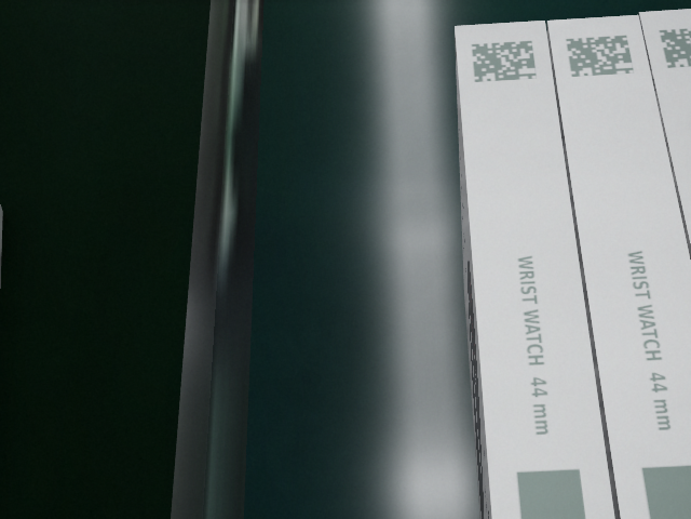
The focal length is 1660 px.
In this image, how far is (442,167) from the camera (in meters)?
0.531

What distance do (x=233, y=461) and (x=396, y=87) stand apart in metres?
0.164

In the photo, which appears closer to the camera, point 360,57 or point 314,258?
point 314,258

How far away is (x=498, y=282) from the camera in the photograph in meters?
0.355

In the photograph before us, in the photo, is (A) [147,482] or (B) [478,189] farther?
(A) [147,482]

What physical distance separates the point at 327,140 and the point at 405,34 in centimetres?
6.1

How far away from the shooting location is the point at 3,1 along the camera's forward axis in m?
0.620

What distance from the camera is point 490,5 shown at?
23.22 inches

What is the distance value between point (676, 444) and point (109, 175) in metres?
0.273

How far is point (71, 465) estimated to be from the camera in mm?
460

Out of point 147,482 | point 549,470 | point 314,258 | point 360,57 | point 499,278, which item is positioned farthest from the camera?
point 360,57

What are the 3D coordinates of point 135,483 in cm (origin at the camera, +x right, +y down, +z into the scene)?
(-5.7, 6.1, 45.4)

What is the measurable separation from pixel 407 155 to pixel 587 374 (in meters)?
0.211

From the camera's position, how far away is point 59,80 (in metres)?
0.583

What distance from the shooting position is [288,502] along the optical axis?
44.2cm

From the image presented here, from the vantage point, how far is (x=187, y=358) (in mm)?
483

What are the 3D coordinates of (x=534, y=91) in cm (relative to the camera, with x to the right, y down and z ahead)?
(4.6, -4.1, 40.0)
